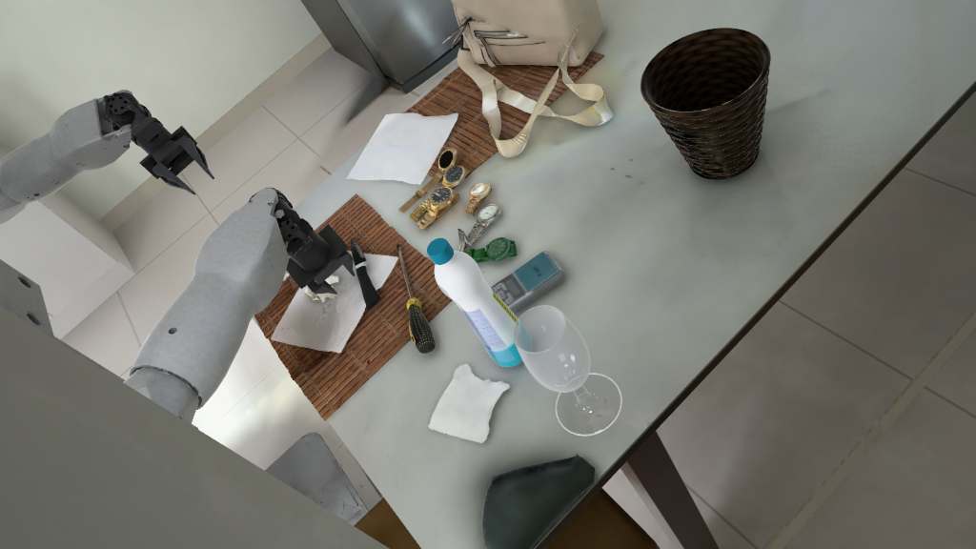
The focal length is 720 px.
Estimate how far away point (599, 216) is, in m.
1.193
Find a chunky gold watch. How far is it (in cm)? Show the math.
Location: (440, 207)
Opposite edges: (417, 224), (452, 189)
Size in pixels = sqrt((452 - 417)**2 + (224 - 189)**2) = 49 px
Actual size ~ 9.3 cm
Distance = focal length * actual size / size in pixels = 720 * 9.3 / 49 = 136.7 cm
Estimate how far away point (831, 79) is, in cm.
116.6
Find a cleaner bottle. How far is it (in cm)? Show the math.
Location: (497, 330)
Opposite edges: (468, 321), (499, 298)
Size in pixels = sqrt((499 - 468)**2 + (321 - 298)**2) = 39 px
Actual size ~ 5.4 cm
Distance = focal length * actual size / size in pixels = 720 * 5.4 / 39 = 99.7 cm
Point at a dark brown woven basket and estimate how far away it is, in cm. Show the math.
Location: (728, 70)
Opposite edges: (696, 174), (709, 29)
Size in pixels = sqrt((709 - 696)**2 + (174 - 29)**2) = 146 px
Actual size ~ 21.5 cm
Distance = focal length * actual size / size in pixels = 720 * 21.5 / 146 = 106.0 cm
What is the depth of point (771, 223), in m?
1.051
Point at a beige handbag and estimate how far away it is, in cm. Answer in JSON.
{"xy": [503, 35], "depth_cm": 145.8}
